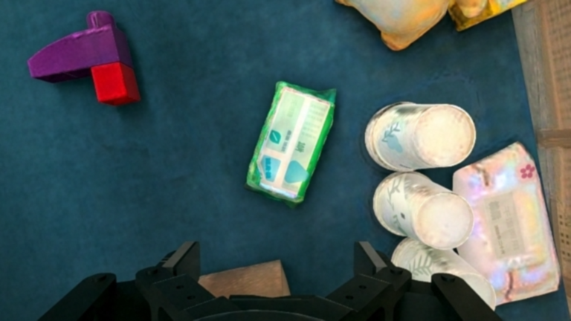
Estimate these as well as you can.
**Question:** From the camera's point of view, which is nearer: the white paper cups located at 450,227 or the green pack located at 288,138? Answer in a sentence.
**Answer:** Between the white paper cups located at 450,227 and the green pack located at 288,138, the one closer to the camera is the white paper cups.

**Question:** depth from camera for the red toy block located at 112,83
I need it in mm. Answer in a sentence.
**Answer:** The picture puts the red toy block located at 112,83 at a depth of 334 mm.

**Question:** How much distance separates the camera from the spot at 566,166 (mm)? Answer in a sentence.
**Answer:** The spot at 566,166 has a depth from the camera of 1027 mm.

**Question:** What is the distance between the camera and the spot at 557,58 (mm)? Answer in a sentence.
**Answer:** Measured from the camera, the spot at 557,58 is 1004 mm away.

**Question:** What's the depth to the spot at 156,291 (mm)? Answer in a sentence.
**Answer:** Measured from the camera, the spot at 156,291 is 107 mm away.

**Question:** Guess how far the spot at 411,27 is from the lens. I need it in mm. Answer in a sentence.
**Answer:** Relative to the camera, the spot at 411,27 sits at a depth of 308 mm.

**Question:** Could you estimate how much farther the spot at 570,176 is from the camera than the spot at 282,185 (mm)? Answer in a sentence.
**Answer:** The front-to-back separation from the spot at 282,185 back to the spot at 570,176 is 674 mm.

